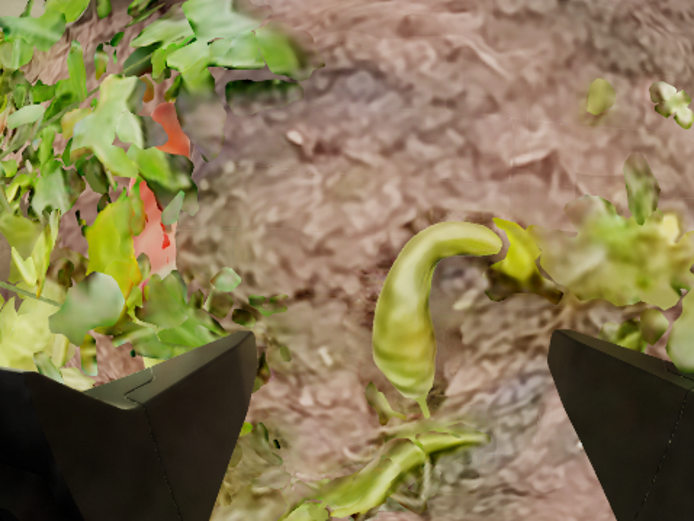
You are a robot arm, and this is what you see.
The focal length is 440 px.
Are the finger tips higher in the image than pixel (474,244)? no
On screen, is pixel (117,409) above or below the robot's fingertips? below
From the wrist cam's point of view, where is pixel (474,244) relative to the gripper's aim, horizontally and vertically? right by 21 millimetres, up by 24 millimetres
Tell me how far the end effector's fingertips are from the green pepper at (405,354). roughly 19 millimetres
